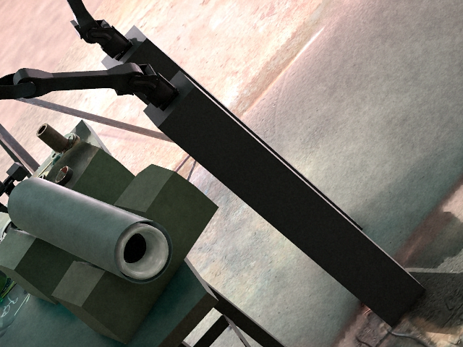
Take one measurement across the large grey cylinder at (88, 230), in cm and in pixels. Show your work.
Actual span ≈ 12.9 cm
Endpoints: (77, 256), (102, 201)
Apparent span = √((102 − 77)² + (256 − 201)²) = 60 px
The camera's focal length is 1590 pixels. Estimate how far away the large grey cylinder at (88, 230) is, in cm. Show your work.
Distance = focal length × actual span ÷ apparent span = 1590 × 12.9 ÷ 60 = 341.9 cm
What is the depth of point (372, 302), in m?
4.309
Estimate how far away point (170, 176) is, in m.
3.398
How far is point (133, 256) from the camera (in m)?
3.317
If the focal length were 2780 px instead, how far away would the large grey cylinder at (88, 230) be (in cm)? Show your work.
Distance = focal length × actual span ÷ apparent span = 2780 × 12.9 ÷ 60 = 597.7 cm
